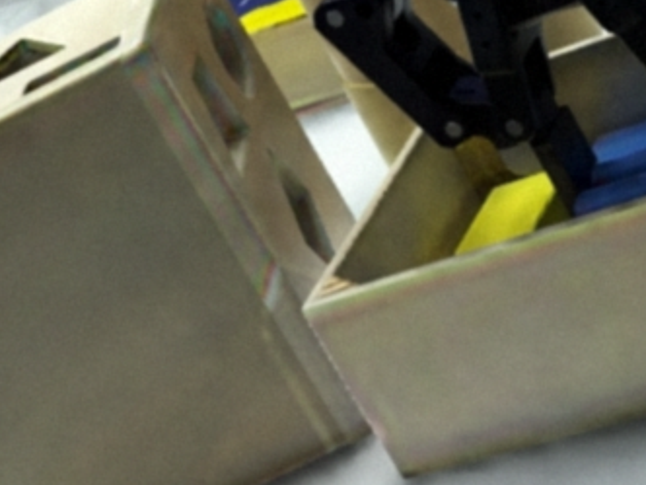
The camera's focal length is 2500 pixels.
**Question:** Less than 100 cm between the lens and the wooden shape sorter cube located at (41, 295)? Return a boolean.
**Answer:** true

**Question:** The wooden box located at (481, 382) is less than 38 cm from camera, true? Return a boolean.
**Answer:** false

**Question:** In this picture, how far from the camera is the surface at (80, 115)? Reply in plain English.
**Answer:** Somewhere near 72.6 cm.

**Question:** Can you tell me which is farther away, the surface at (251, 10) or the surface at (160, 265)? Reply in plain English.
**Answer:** The surface at (251, 10).

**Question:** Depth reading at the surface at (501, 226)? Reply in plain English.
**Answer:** The camera is 76.6 cm from the surface at (501, 226).

